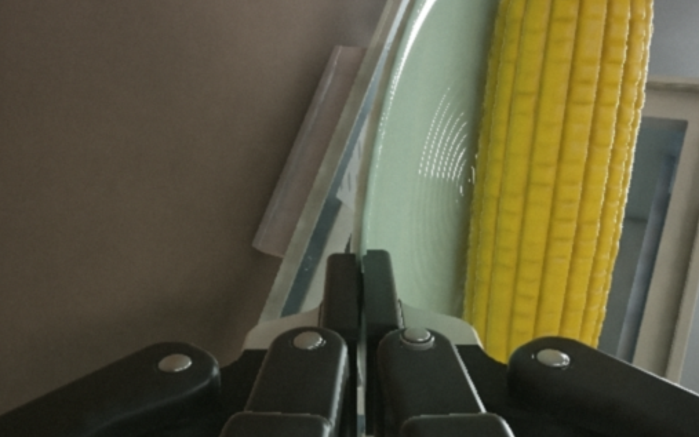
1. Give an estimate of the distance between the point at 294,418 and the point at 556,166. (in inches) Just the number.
5.3
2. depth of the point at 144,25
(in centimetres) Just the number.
22.4
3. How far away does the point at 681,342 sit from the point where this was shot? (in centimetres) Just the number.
32.6
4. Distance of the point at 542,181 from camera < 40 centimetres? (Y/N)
Y.
